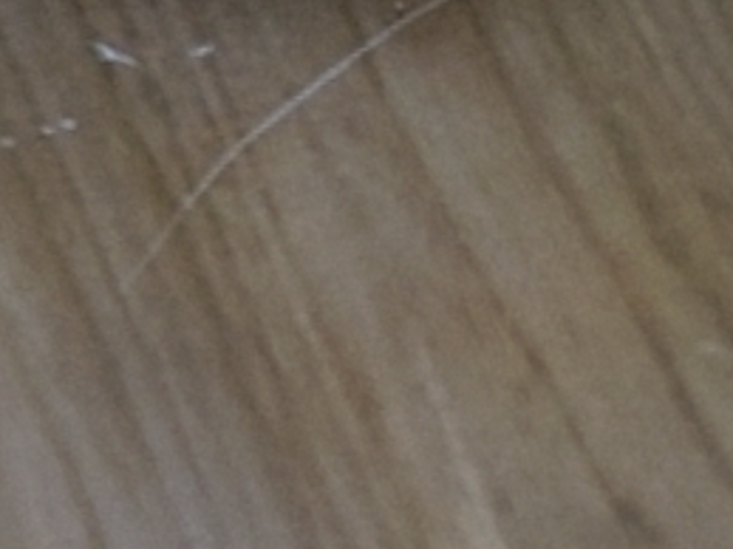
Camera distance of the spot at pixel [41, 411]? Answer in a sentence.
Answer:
The distance between the camera and the spot at pixel [41, 411] comes out to 99.2 centimetres.
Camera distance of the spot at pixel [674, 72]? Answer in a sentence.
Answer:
The distance between the camera and the spot at pixel [674, 72] comes out to 104.6 centimetres.
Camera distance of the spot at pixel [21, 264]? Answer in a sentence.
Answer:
The distance between the camera and the spot at pixel [21, 264] comes out to 101.4 centimetres.
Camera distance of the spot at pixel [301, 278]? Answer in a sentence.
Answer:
The distance between the camera and the spot at pixel [301, 278] comes out to 101.3 centimetres.
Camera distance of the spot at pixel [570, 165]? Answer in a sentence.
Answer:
The distance between the camera and the spot at pixel [570, 165] comes out to 103.1 centimetres.
